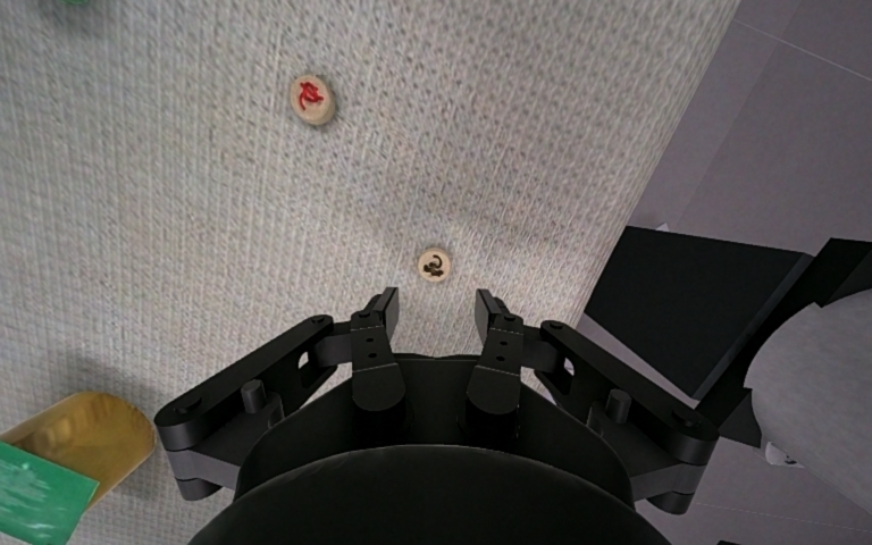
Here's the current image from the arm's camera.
Give the two-axis move, ignoring depth, that centers the gripper on the yellow tape roll.
Left by 28.4 cm; down by 11.5 cm
How far must the end effector move forward until its tips are level with the yellow tape roll?
1.7 cm
Check whether point (754, 412) sits less than 20 cm away from the jaw tips. Return a boolean.
False
What's the z-distance of point (773, 392) from the camera?
18.7 cm
How far must you still advance to be level with point (626, 248)?
20.8 cm
What two moves in the plane normal to the approach direction would put the TCP in line with point (773, 392)?
Right by 24.8 cm; down by 7.4 cm
How far must the arm move sideways so the gripper is aligned with point (626, 248)?
Right by 26.2 cm
